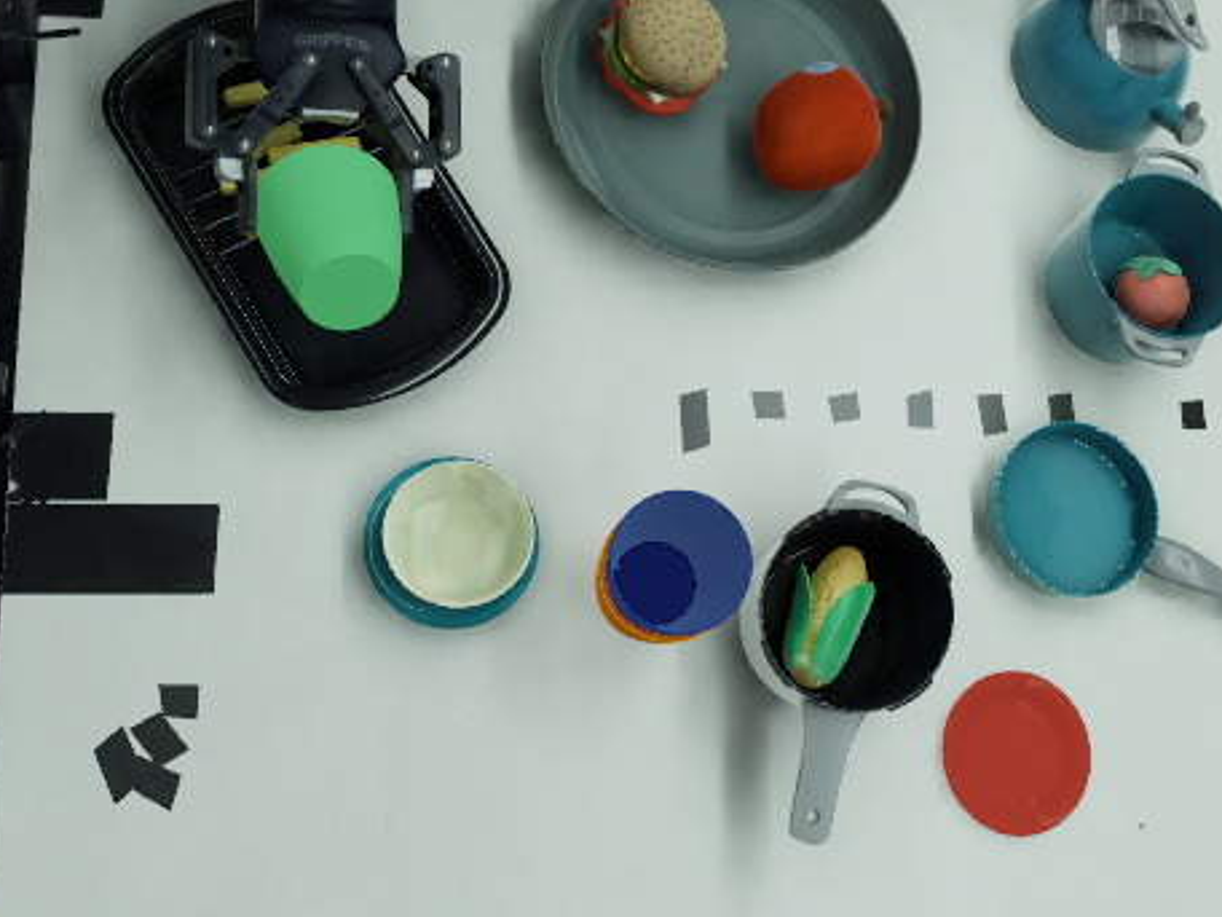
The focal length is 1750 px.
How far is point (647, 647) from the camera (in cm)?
102.5
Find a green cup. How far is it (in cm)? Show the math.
Position in the image: (352, 277)
Edges: (329, 145), (329, 329)
Apparent size = 329 - 145 = 184 px
Real size ~ 10.0 cm
Depth = focal length * real size / apparent size = 1750 * 10.0 / 184 = 95.1 cm
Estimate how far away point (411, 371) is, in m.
0.999
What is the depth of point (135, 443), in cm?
97.1
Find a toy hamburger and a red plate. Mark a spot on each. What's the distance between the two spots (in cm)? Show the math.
Toy hamburger: at (682, 54), depth ~ 107.7 cm
Red plate: at (1003, 781), depth ~ 106.5 cm
Offset in the image plane ~ 48.6 cm
Depth offset = 107.7 - 106.5 = 1.2 cm
Straight-line distance = sqrt(offset in the image plane**2 + depth offset**2) = sqrt(48.6**2 + 1.2**2) = 48.6 cm
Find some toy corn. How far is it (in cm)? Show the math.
Position in the image: (837, 585)
Edges: (810, 689), (845, 547)
Apparent size = sqrt((845 - 810)**2 + (689 - 547)**2) = 146 px
Real size ~ 8.5 cm
Depth = focal length * real size / apparent size = 1750 * 8.5 / 146 = 101.9 cm
